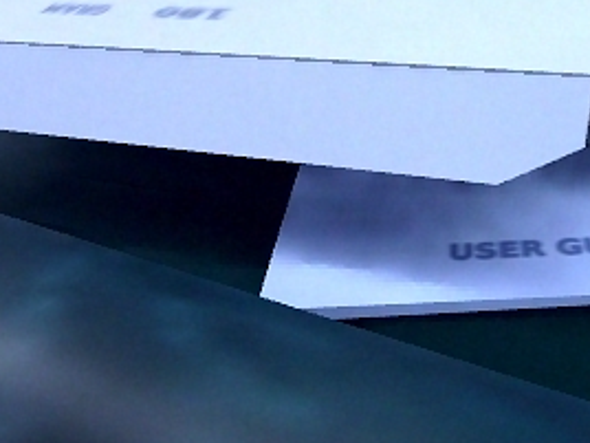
<question>Range to the spot at pixel (214, 408)? (Unit: inches)</question>
<answer>The spot at pixel (214, 408) sits about 3.1 in away.</answer>
<question>What is the Euclidean distance between the spot at pixel (150, 340) and the spot at pixel (164, 124)? (Unit: inches)</question>
<answer>Looks like 1.0 in.</answer>
<question>Distance between the spot at pixel (467, 100) and the spot at pixel (214, 408) please
(Unit: inches)</question>
<answer>Best guess: 1.4 in.</answer>
<question>Could you estimate how far the spot at pixel (150, 340) is from the camera? (Unit: inches)</question>
<answer>Roughly 3.5 in from the viewpoint.</answer>
<question>How much distance lies between the spot at pixel (518, 87) and the spot at pixel (302, 422), point to point? (Unit: inches)</question>
<answer>About 1.4 in, straight-line.</answer>
<question>What distance is the spot at pixel (302, 422) from the camera at? (Unit: inches)</question>
<answer>2.9 in, roughly.</answer>
<question>How far from the camera would you say the spot at pixel (164, 124) is? (Unit: inches)</question>
<answer>It's roughly 4.0 in from the lens.</answer>
